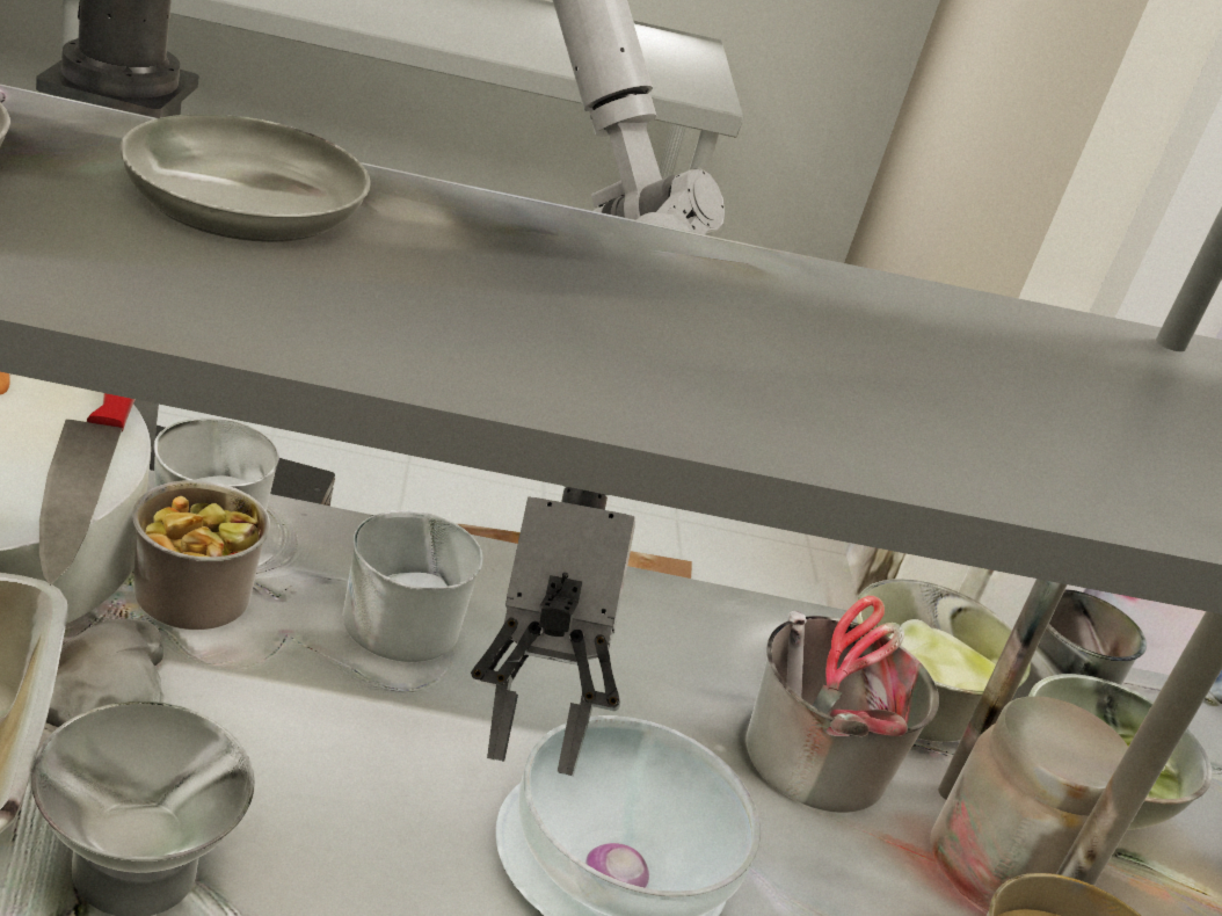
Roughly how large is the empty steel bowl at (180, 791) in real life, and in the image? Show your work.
Real size: about 15.6 cm
Edge pixels: (31, 787), (253, 787)
Size in pixels = 253 - 31 = 222 px
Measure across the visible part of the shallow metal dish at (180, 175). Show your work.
Real size: about 16.6 cm
Edge pixels: (123, 161), (365, 195)
Size in pixels = sqrt((365 - 123)^2 + (195 - 161)^2) = 244 px
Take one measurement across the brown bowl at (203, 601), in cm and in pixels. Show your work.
Real size: about 14.4 cm
Edge pixels: (201, 480), (201, 629)
Size in pixels = 629 - 480 = 149 px
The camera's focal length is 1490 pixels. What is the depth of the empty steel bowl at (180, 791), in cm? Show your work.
Depth = focal length * real size / size in pixels = 1490 * 15.6 / 222 = 104.7 cm
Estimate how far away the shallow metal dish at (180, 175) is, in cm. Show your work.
Depth = focal length * real size / size in pixels = 1490 * 16.6 / 244 = 101.4 cm
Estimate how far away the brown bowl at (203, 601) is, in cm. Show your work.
Depth = focal length * real size / size in pixels = 1490 * 14.4 / 149 = 144.0 cm
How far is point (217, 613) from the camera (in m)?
1.366
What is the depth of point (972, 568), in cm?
294.6
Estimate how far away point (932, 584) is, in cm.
153.9
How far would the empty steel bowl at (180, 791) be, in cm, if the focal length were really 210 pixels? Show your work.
Depth = focal length * real size / size in pixels = 210 * 15.6 / 222 = 14.8 cm
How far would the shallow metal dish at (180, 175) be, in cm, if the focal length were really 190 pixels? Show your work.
Depth = focal length * real size / size in pixels = 190 * 16.6 / 244 = 12.9 cm
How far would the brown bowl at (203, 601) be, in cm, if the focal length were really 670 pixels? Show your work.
Depth = focal length * real size / size in pixels = 670 * 14.4 / 149 = 64.8 cm
